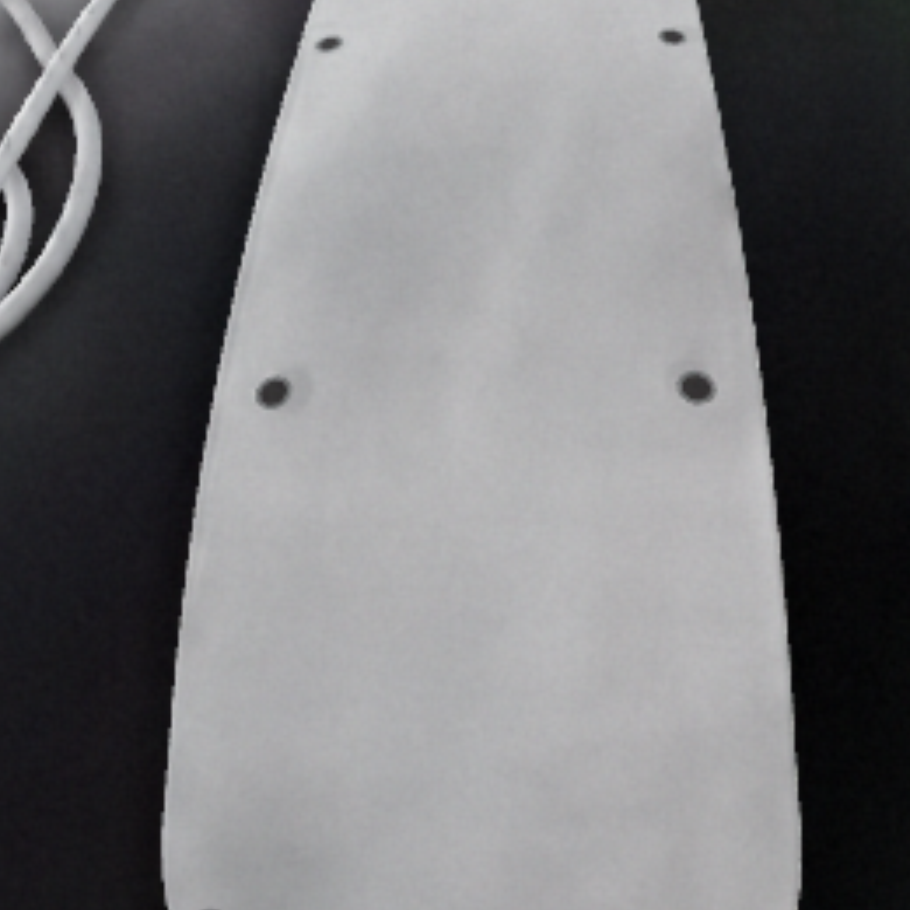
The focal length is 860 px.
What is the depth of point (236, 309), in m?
0.140
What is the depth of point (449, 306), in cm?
14.0
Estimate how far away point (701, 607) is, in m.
0.124
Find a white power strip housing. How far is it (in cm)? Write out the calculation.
Position in the image: (519, 432)
Opposite edges: (192, 519), (772, 480)
Apparent size = √((772 − 192)² + (519 − 480)²) = 581 px
Actual size ≈ 9.1 cm
Depth = focal length × actual size ÷ apparent size = 860 × 9.1 ÷ 581 = 13.5 cm
